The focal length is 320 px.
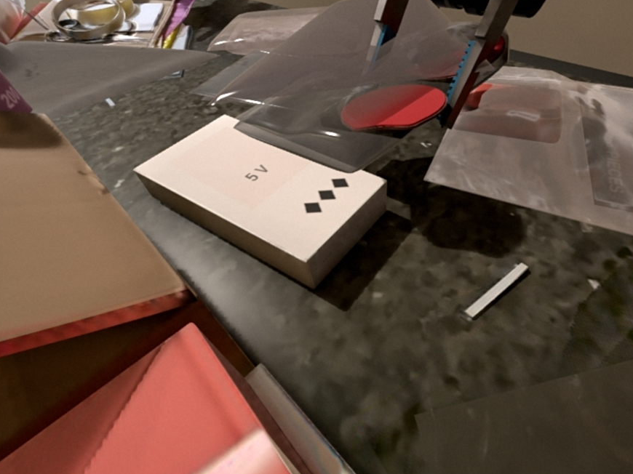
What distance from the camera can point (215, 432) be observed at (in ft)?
0.237

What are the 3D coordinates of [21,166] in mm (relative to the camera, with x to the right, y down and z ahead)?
(-117, -28, 132)

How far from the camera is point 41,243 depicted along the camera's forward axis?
0.098 m

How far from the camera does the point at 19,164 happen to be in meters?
0.132

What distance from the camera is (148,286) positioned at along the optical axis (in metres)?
0.094

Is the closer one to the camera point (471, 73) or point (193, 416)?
point (193, 416)

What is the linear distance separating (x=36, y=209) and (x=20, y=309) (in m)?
0.051

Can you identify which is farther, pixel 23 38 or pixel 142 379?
pixel 23 38

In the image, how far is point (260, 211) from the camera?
0.676 ft

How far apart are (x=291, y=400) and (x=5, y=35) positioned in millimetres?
674

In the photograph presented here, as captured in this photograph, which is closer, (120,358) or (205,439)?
(205,439)

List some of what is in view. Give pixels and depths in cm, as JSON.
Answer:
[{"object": "small white strip", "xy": [474, 310], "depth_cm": 17.3}, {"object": "tan tape ring", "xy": [57, 7], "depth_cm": 48.6}, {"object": "white box", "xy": [320, 275], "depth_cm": 19.4}, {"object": "pink plastic mailer", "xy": [171, 22], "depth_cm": 52.9}]

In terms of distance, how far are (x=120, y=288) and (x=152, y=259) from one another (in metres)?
0.016

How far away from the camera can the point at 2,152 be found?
137 millimetres

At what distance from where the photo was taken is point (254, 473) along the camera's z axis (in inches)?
2.61

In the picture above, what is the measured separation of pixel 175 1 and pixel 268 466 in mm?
725

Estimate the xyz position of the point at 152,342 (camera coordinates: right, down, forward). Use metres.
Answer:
(-0.051, 0.033, 0.100)

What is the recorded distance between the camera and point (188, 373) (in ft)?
0.270
